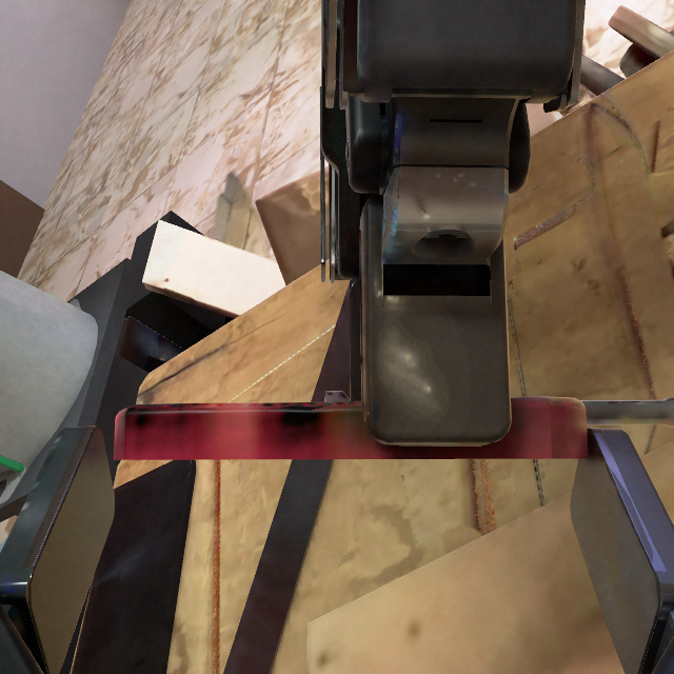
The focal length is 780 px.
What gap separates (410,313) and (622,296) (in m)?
0.176

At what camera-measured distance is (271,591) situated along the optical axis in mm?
311

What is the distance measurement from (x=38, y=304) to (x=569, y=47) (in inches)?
20.71

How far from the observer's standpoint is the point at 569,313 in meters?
0.281

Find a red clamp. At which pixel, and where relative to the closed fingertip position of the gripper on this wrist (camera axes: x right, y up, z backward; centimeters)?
(160, 432), offset (-2.9, 0.2, 3.3)

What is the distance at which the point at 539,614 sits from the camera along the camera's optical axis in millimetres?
218

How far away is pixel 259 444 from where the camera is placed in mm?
118

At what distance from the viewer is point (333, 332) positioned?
37.2 cm

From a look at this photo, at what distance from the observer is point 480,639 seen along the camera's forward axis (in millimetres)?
226

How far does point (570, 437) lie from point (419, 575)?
13.9 cm

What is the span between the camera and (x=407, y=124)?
0.347 feet

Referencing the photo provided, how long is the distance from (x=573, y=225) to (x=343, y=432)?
0.213 m

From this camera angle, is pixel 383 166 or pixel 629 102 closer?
pixel 383 166

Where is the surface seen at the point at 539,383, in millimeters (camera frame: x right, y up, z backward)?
(72, -17, -274)

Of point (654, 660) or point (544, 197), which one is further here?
point (544, 197)

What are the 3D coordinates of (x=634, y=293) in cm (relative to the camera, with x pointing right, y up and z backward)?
(10.2, 1.5, -26.6)

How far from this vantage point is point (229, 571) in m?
0.338

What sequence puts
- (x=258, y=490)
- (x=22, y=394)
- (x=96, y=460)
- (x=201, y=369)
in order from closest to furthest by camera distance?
(x=96, y=460), (x=258, y=490), (x=201, y=369), (x=22, y=394)
